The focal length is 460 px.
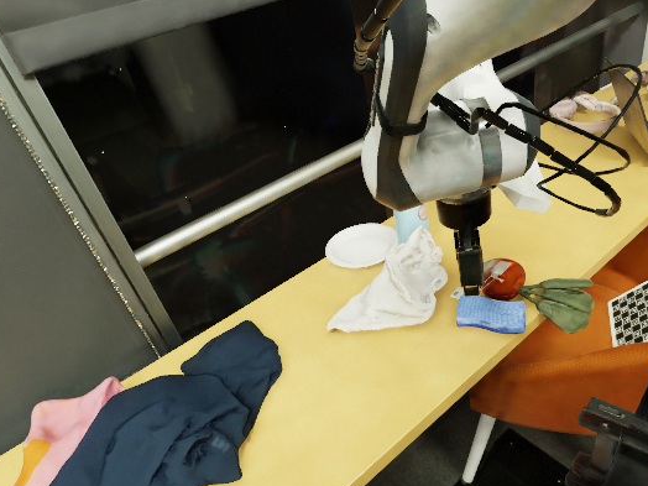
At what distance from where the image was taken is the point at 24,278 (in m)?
0.758

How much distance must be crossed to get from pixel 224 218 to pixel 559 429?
2.719 ft

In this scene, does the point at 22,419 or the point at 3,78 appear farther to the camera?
the point at 22,419

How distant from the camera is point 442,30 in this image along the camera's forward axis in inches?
11.42

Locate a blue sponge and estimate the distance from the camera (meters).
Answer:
[484, 317], 0.754 meters

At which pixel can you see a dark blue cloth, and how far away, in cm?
[145,428], 66.4 cm

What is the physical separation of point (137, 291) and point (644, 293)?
3.668 feet

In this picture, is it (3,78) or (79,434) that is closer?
(3,78)

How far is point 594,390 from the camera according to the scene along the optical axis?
0.790 m

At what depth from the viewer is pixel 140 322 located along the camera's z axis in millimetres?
897

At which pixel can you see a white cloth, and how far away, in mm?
(412, 299), 787 mm

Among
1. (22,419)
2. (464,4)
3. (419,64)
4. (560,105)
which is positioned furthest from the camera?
(560,105)

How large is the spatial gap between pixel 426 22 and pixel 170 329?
81.4 centimetres

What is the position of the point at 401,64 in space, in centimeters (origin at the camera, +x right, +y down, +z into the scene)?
(5.5, -12.5, 32.2)

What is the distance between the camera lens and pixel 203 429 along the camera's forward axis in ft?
2.131

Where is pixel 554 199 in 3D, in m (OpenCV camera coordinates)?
(0.534, -0.099, 1.038)

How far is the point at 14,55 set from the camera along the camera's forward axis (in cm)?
65.3

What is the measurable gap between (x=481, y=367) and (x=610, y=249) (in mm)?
386

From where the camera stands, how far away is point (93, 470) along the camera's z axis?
656mm

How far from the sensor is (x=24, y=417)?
2.720ft
